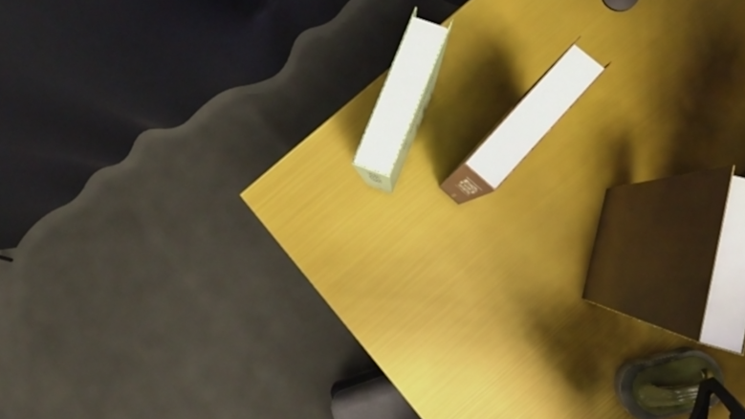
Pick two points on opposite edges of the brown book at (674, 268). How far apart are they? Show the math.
True size ≈ 16.9 cm
Edges: (661, 330), (697, 171)
Size in the image = √((697 - 661)² + (330 - 171)²) = 163 px
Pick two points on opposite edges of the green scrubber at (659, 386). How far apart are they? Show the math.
True size ≈ 14.3 cm
Edges: (617, 397), (721, 370)
Size in the image = √((721 - 617)² + (397 - 370)²) = 107 px
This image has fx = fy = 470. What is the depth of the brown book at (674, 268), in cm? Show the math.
Depth = focal length × true size / size in the image = 470 × 16.9 / 163 = 48.7 cm
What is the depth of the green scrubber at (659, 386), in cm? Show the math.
Depth = focal length × true size / size in the image = 470 × 14.3 / 107 = 62.8 cm
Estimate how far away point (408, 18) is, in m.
1.54
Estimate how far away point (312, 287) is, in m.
1.47
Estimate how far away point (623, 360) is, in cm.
67.7
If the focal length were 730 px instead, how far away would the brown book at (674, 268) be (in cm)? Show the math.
Depth = focal length × true size / size in the image = 730 × 16.9 / 163 = 75.7 cm
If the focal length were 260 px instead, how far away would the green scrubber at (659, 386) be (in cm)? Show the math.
Depth = focal length × true size / size in the image = 260 × 14.3 / 107 = 34.7 cm
